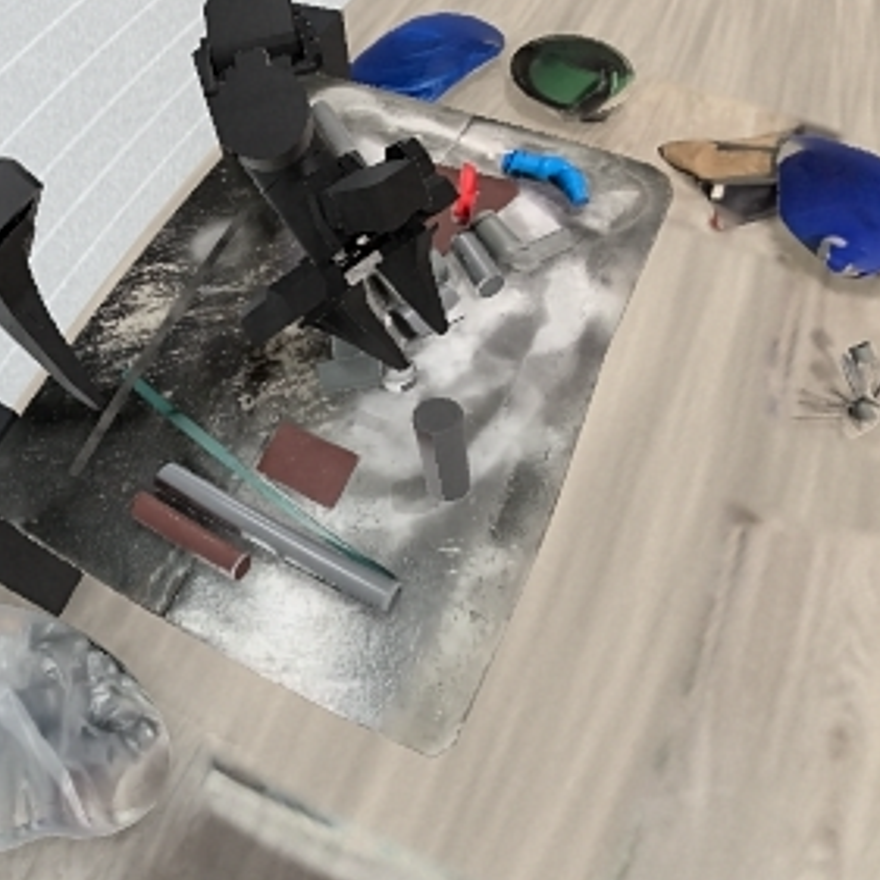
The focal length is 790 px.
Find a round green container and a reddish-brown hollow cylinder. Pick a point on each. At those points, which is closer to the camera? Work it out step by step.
Round green container: at (599, 86), depth ≈ 113.4 cm
Reddish-brown hollow cylinder: at (195, 537), depth ≈ 52.2 cm
Comparison: 52.2 < 113.4
Answer: reddish-brown hollow cylinder
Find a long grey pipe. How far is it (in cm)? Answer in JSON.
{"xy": [327, 571], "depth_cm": 50.9}
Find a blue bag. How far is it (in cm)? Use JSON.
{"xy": [822, 180], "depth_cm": 99.4}
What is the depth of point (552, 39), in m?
1.217
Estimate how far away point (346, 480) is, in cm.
57.0
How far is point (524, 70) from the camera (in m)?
1.192
